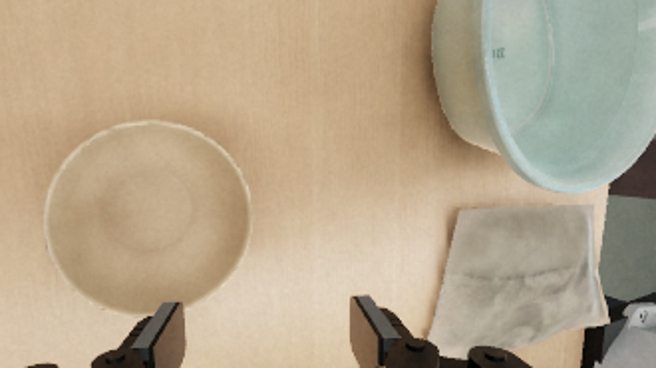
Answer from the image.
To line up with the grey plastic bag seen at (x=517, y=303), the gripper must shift right.
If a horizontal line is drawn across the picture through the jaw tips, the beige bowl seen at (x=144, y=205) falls above it.
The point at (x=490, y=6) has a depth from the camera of 22 centimeters.
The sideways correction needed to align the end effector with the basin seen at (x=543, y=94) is 26 centimeters right.
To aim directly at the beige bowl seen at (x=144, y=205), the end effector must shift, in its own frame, up.
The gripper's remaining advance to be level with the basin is 23 centimeters.
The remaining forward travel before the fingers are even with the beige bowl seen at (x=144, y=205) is 9 centimeters.
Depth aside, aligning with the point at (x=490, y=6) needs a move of 13 centimeters right and 15 centimeters up.
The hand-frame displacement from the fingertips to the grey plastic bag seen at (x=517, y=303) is 23 centimeters right, 7 centimeters down and 19 centimeters forward.
